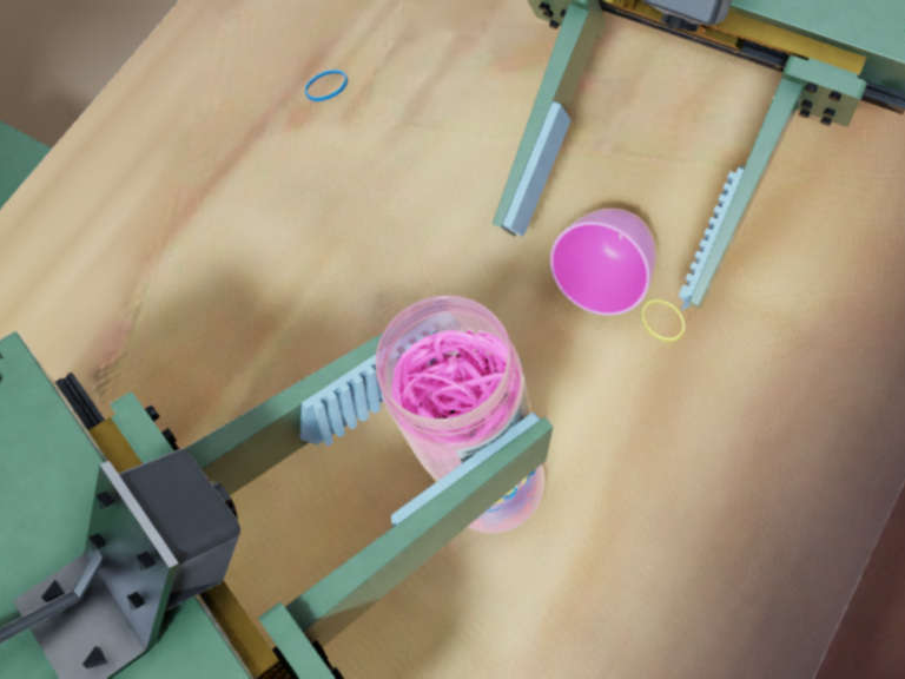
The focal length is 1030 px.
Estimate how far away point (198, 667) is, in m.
0.221
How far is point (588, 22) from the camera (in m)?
0.354
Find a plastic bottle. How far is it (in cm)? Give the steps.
Pixel: (471, 435)
Endpoints: (405, 308), (493, 442)
Apparent size = √((493 − 405)² + (442 − 308)²) = 160 px
True size ≈ 4.0 cm
Distance = focal length × true size / apparent size = 1030 × 4.0 / 160 = 25.8 cm
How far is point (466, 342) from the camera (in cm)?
27.5
